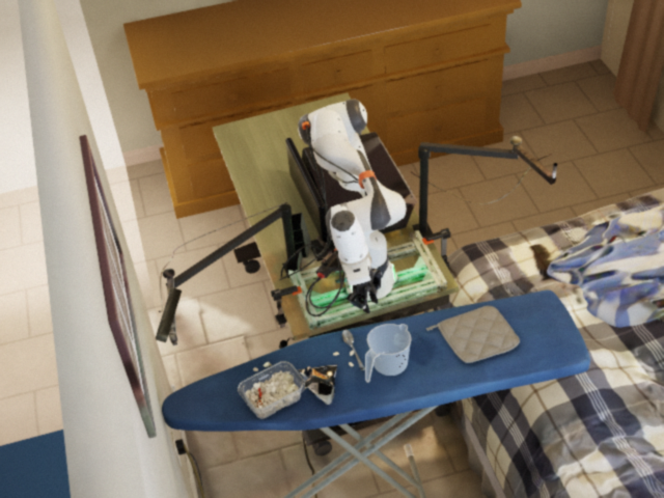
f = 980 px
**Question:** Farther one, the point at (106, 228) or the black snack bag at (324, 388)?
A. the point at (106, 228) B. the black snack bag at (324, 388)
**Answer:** B

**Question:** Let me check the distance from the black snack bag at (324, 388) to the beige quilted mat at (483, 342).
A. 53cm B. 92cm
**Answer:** A

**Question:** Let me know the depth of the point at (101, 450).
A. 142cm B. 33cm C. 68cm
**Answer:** A

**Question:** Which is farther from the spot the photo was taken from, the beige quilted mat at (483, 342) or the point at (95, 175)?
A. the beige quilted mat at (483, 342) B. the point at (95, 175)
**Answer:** A

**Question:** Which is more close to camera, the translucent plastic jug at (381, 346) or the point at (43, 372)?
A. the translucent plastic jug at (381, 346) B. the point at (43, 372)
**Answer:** A

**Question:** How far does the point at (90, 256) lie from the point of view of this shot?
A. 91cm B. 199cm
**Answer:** B

